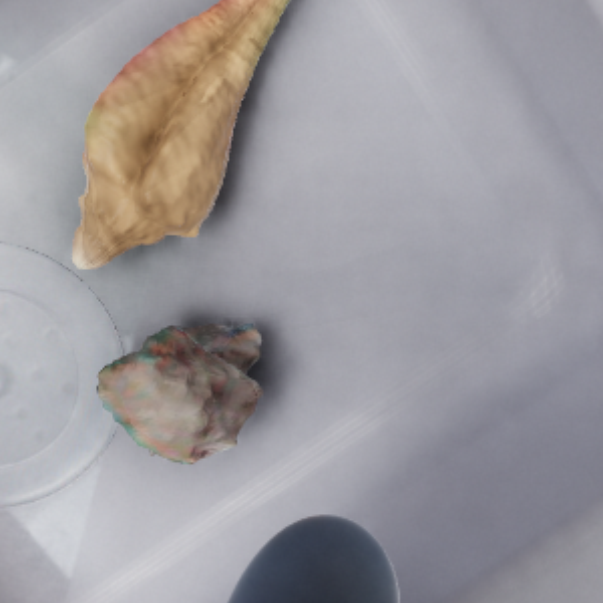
The distance between the lens and the brown seashell at (171, 159) is 0.203 meters.
The range from the camera to pixel (449, 467) is 0.226 meters.
The z-distance from the camera to the grey brown rock at (193, 390) is 0.212 meters.
Pixel (517, 302) appears at a camera distance of 0.240 meters.
From the lens, pixel (330, 338) is about 0.239 meters away.
distance from the grey brown rock at (193, 390) to the brown seashell at (171, 159) is roughly 0.047 meters
The z-distance from the camera to pixel (396, 155) is 0.232 meters.
From pixel (396, 155) to pixel (449, 467) it is 0.070 meters.
